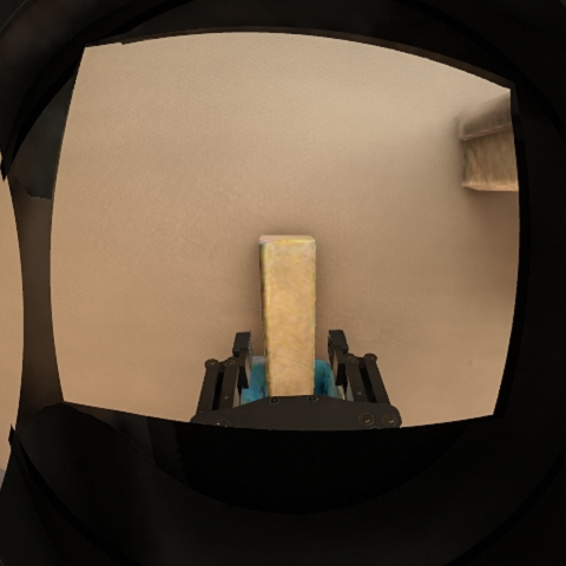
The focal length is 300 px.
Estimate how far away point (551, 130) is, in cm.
1.4
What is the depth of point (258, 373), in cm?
22.7
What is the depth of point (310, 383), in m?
0.199
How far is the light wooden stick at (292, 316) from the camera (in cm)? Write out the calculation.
Real size ~ 3.2 cm
Endpoints: (262, 316), (314, 316)
Apparent size = 314 - 262 = 52 px
Distance from the camera = focal length * real size / apparent size = 300 * 3.2 / 52 = 18.5 cm
